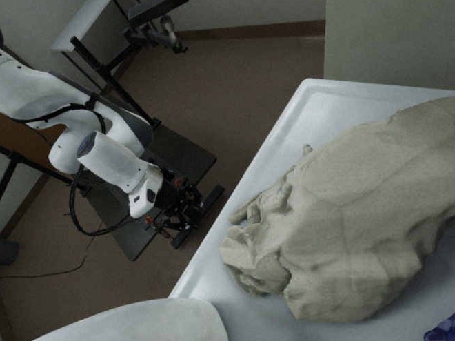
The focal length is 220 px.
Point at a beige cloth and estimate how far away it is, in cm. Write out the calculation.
Pixel: (373, 186)
Opposite edges: (341, 133), (436, 247)
Size in pixels = sqrt((436 - 341)^2 + (247 - 133)^2) = 148 px
Actual size: about 15.1 cm
Depth = focal length * actual size / size in pixels = 220 * 15.1 / 148 = 22.4 cm
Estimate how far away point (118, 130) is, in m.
0.521
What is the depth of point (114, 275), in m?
1.929
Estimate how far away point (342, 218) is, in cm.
23.0
